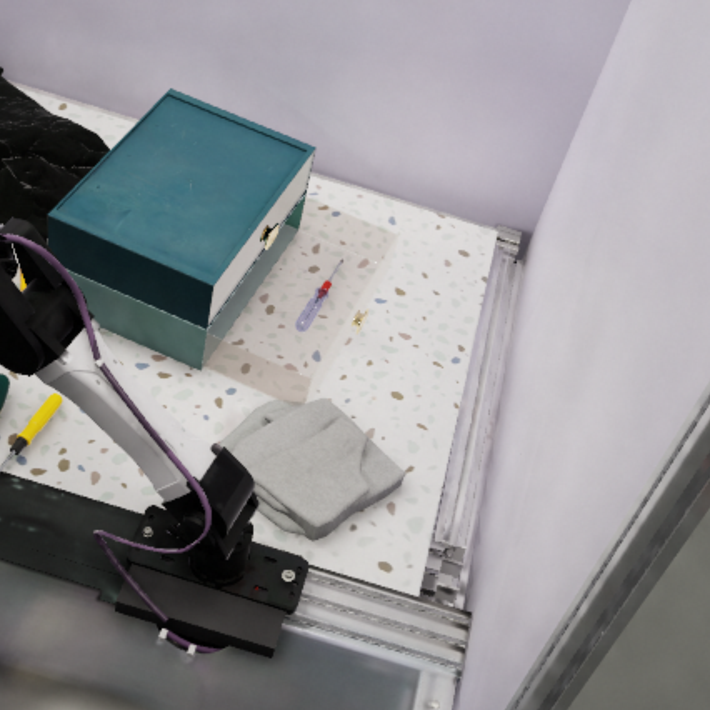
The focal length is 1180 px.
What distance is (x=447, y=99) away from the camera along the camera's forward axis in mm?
1761

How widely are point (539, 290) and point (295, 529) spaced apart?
19.54 inches

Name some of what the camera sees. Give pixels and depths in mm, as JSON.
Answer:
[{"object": "grey folded cloth", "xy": [305, 457], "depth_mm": 1452}, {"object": "teal box", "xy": [227, 224], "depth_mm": 1523}]

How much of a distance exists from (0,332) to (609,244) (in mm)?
616

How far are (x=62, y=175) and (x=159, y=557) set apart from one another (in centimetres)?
62.3

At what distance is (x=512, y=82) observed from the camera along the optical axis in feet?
5.63

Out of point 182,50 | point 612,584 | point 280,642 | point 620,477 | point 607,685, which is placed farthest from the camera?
point 607,685

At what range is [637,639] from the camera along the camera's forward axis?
2.34 m

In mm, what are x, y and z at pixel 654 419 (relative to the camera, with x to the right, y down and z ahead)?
(212, 45, 835)

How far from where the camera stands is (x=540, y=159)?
179.7 cm

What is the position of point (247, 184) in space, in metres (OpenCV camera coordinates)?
(-0.144, -0.229, 1.583)

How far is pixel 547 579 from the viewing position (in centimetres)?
103.4

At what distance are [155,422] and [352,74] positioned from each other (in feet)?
2.52

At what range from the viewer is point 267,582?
1328mm

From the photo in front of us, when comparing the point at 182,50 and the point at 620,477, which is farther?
the point at 182,50

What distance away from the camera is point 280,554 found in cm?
135.7

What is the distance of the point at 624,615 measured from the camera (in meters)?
0.77

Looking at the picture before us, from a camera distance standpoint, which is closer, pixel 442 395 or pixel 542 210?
pixel 442 395
